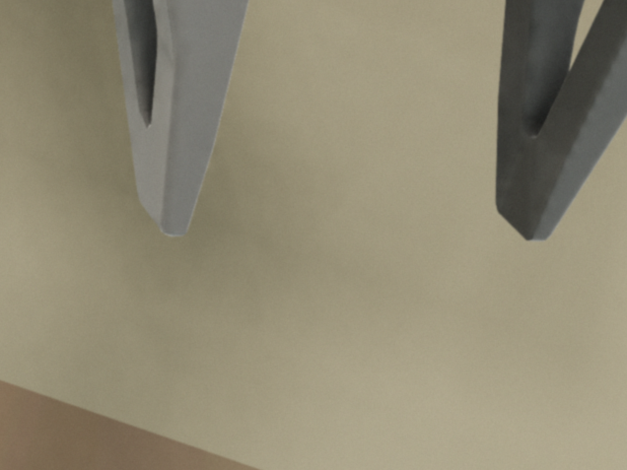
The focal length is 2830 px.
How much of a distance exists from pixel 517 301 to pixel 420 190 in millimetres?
67

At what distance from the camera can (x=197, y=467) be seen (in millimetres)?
1209

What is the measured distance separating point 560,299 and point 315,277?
11.9 centimetres

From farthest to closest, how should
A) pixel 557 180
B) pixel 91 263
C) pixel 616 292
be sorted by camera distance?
pixel 616 292 → pixel 91 263 → pixel 557 180

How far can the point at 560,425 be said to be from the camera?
4.185ft

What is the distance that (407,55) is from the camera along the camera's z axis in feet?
4.296

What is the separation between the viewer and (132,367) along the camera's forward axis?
3.981 feet

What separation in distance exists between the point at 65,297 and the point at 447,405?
0.588 ft

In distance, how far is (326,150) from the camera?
1.279m

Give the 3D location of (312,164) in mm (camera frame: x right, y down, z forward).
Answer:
(-1, -32, 1274)

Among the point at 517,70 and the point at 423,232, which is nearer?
the point at 517,70

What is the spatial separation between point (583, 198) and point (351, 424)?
167 millimetres

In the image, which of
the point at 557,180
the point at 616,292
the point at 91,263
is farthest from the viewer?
the point at 616,292

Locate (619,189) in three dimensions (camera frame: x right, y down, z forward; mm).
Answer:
(144, -21, 1326)

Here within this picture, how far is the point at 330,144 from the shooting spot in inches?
50.42

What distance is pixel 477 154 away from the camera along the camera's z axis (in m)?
1.305

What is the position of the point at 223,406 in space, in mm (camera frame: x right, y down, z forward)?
(-39, 74, 1222)

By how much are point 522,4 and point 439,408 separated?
83.6 cm

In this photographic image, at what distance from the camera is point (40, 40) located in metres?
1.248

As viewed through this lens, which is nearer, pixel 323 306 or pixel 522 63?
pixel 522 63

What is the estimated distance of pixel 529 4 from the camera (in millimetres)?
427

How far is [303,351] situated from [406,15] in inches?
6.95

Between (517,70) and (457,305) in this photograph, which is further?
(457,305)
